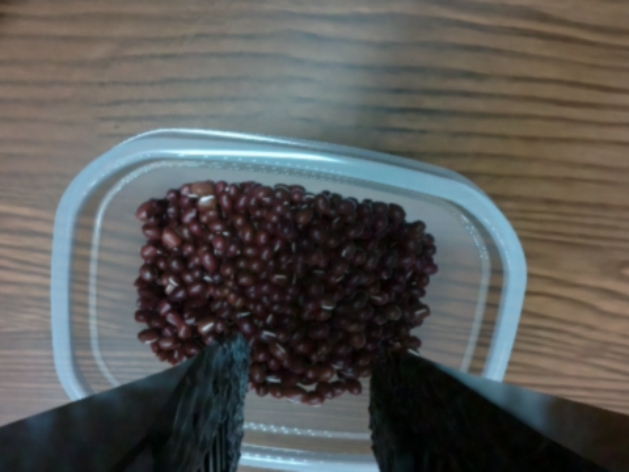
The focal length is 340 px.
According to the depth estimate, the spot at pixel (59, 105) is 16.9 cm from the camera.
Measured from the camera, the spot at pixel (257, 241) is 14.5 cm away.
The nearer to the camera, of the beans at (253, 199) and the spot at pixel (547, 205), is the beans at (253, 199).
